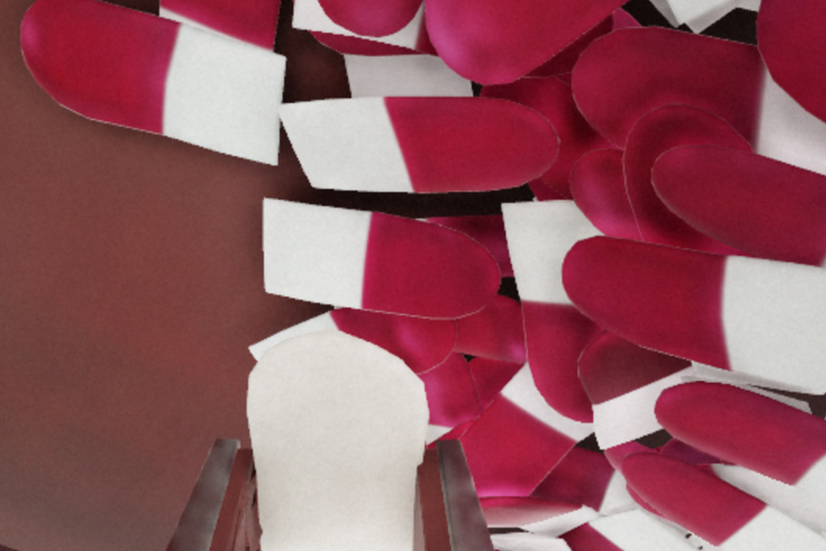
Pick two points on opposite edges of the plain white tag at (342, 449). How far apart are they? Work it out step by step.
Real size ≈ 2.3 cm
Edge pixels: (252, 449), (424, 449)
Size in pixels = 424 - 252 = 172 px
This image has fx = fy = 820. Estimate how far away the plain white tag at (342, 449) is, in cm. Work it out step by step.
Depth = focal length · real size / size in pixels = 820 · 2.3 / 172 = 11.0 cm
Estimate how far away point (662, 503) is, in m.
0.186
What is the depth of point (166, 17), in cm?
15.2
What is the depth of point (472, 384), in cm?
20.1
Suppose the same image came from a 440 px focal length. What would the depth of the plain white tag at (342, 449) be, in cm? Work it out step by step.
Depth = focal length · real size / size in pixels = 440 · 2.3 / 172 = 5.9 cm
